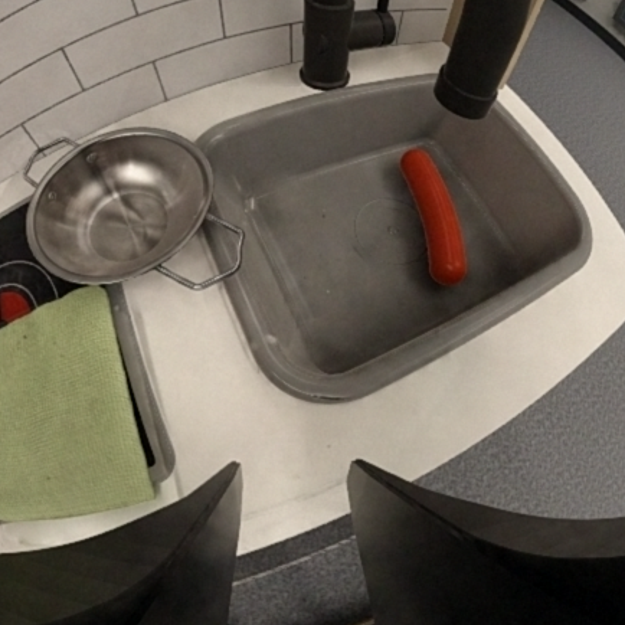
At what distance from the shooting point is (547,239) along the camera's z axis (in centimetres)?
23.4

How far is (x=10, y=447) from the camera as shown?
0.438 ft

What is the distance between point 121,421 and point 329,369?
12.9cm

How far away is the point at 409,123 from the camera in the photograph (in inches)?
10.61

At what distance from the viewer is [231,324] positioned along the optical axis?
0.562 ft

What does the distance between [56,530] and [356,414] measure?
6.36 inches

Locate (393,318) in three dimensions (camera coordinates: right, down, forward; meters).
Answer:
(0.055, 0.004, 0.245)

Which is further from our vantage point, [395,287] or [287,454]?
[395,287]

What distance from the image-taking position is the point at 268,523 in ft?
0.472

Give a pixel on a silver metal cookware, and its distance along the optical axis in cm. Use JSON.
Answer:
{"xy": [134, 202], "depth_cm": 18.6}

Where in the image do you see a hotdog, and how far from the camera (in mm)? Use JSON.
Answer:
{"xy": [425, 189], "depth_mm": 252}

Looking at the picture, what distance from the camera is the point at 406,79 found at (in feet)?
0.756

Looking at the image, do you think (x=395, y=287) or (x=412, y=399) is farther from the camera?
(x=395, y=287)

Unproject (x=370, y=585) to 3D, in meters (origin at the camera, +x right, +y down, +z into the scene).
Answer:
(0.016, 0.066, 0.072)

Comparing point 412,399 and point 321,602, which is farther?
point 321,602

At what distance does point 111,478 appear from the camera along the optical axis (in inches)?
5.40

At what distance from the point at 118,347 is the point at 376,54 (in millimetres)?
286

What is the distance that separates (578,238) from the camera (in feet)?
0.655

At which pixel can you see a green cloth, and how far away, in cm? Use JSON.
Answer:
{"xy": [48, 452], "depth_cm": 13.5}

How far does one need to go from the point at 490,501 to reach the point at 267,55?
930mm
